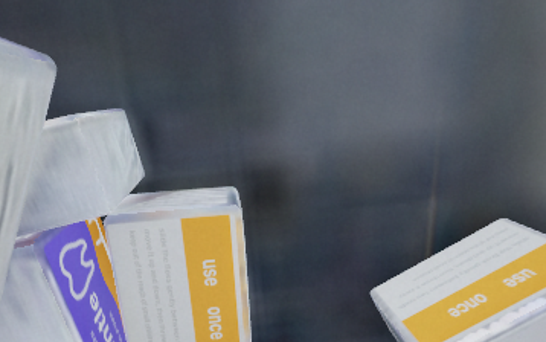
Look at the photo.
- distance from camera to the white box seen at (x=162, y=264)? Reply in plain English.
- The depth is 133 millimeters.
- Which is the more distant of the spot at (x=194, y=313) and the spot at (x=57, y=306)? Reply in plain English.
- The spot at (x=194, y=313) is the farther one.
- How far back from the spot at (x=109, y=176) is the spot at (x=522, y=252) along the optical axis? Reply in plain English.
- Roughly 61 millimeters.
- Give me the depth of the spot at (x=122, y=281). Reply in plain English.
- Maybe 132 millimeters.
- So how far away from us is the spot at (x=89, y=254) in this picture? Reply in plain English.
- About 136 millimeters from the camera.
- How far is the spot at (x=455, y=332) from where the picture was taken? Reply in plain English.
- I'd say 147 millimeters.
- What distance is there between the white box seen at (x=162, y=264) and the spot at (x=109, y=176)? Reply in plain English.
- Close to 46 millimeters.
